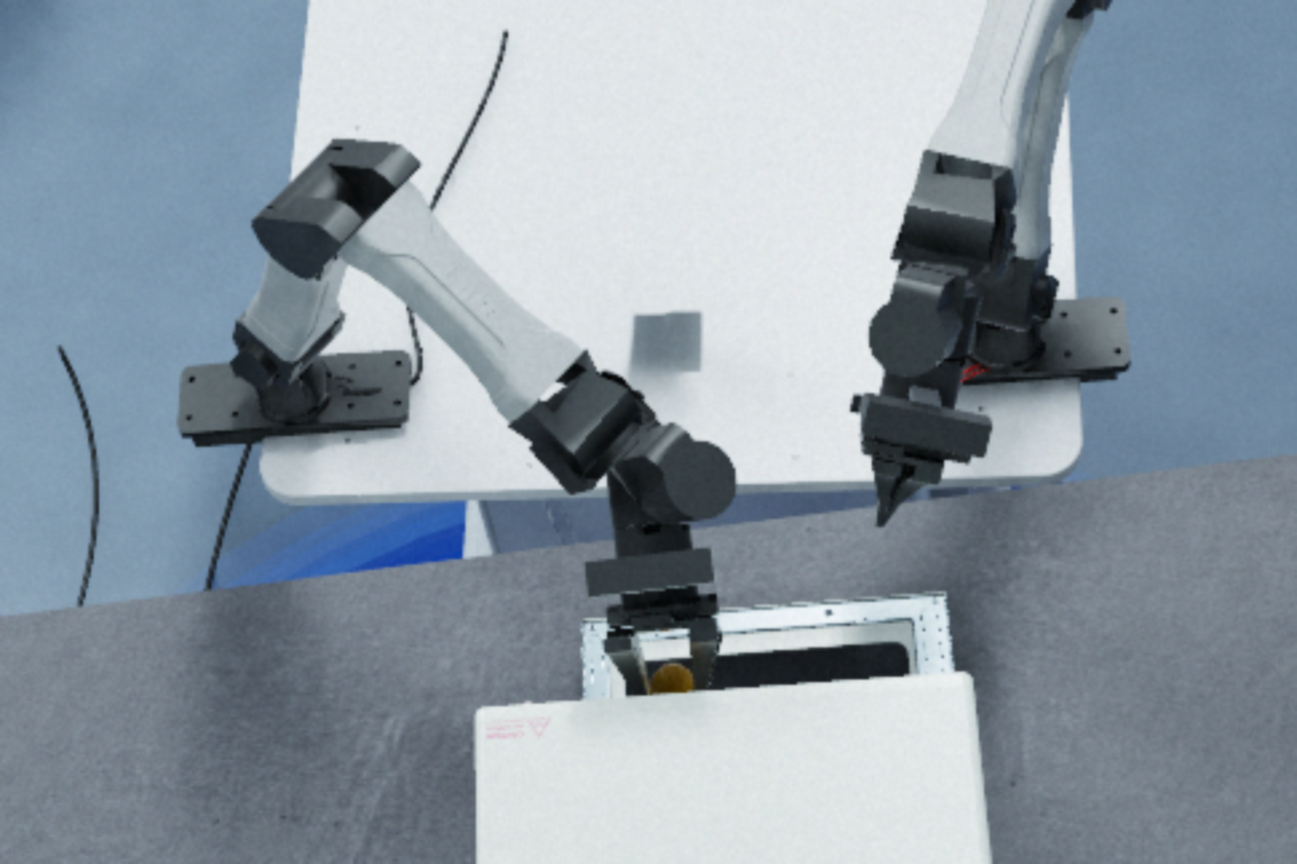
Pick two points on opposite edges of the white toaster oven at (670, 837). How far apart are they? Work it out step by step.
Actual span ≈ 35.9 cm
Edge pixels: (476, 852), (986, 813)
Apparent span = √((986 − 476)² + (852 − 813)²) = 511 px
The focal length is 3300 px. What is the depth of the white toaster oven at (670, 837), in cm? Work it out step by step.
Distance from the camera = focal length × actual span ÷ apparent span = 3300 × 35.9 ÷ 511 = 231.8 cm
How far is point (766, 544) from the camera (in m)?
2.67
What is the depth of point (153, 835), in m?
2.62
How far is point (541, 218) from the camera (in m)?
2.88
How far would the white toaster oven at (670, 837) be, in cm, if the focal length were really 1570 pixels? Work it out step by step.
Distance from the camera = focal length × actual span ÷ apparent span = 1570 × 35.9 ÷ 511 = 110.3 cm
